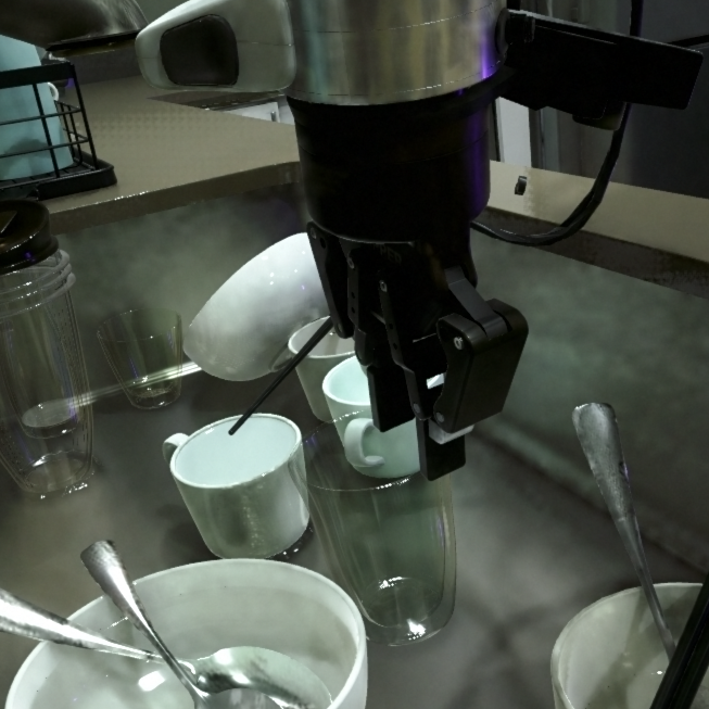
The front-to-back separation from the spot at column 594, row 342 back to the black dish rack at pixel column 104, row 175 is 29.4cm.
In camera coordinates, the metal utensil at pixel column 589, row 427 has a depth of 42.3cm.
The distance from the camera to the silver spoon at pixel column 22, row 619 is 43.0cm.
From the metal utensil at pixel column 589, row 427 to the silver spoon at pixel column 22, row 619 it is 29.1cm.
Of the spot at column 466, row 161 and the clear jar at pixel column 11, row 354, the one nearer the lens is the spot at column 466, row 161.
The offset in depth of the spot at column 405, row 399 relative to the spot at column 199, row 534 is -19.5cm.
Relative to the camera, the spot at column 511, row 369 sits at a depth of 34.3cm.
